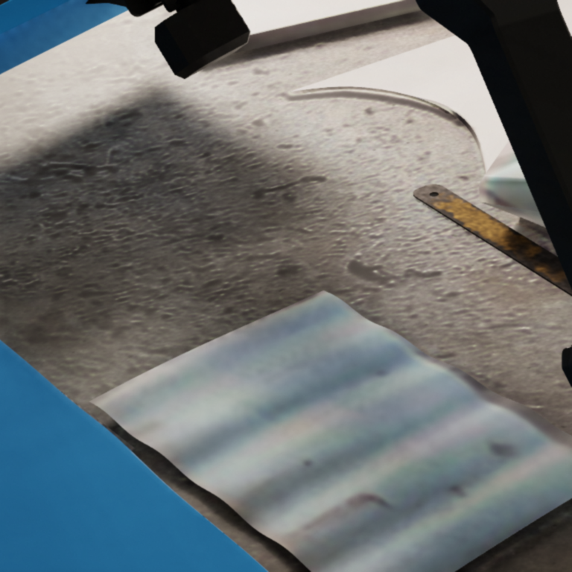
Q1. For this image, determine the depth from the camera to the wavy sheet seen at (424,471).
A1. 1.25 meters.

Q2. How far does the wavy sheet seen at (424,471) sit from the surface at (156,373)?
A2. 0.19 meters.

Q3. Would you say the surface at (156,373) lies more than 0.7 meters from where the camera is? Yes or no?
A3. Yes.

